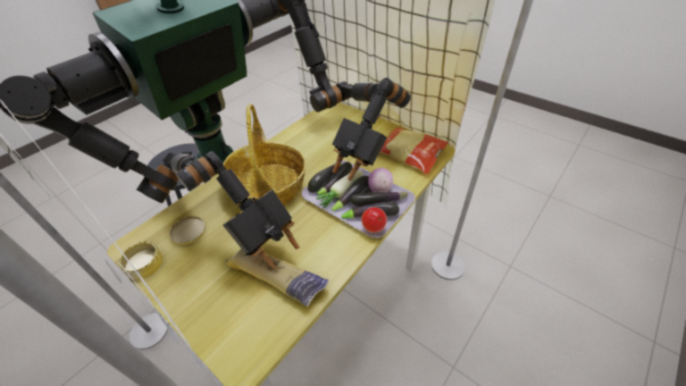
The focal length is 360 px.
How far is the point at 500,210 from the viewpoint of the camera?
2.016 metres

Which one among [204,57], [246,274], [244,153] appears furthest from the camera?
[244,153]

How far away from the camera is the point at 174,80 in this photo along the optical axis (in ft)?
3.199

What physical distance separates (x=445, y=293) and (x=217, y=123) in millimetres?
1233

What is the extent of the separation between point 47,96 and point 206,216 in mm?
468

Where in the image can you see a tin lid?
[190, 226]

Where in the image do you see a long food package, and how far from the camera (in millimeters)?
[288,278], 858 millimeters

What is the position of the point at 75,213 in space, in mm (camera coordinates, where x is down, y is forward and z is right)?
(125, 2124, -1587)

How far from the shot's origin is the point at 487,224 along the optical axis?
1.948 meters

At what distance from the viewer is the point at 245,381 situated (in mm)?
744

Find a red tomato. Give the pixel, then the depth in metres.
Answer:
[369, 222], 0.955 metres

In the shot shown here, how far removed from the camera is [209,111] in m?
1.178

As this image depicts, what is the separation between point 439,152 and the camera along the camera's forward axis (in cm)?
119.6

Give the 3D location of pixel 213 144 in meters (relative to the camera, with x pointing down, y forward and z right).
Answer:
(-0.171, 1.261, -0.458)

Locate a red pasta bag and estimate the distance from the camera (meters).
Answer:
(414,155), 1.179 meters

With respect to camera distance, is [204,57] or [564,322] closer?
[204,57]

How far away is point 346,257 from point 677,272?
1.766 metres

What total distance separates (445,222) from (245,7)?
1.438 meters

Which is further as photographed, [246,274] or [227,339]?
[246,274]

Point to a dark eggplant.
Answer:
(345, 200)

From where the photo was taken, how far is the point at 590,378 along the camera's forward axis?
139.5 centimetres

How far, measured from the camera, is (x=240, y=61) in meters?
1.127
